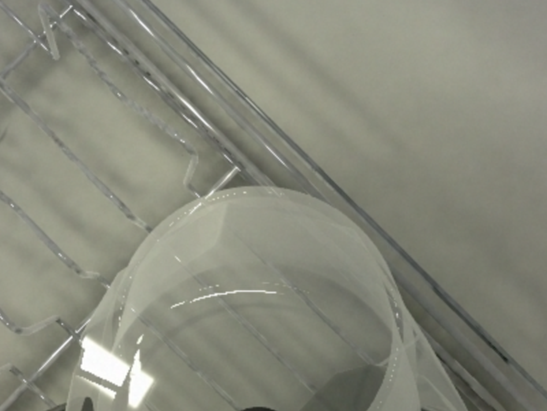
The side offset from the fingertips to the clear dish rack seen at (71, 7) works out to 8.4 cm to the left.
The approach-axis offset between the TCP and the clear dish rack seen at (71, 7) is 21.1 cm.
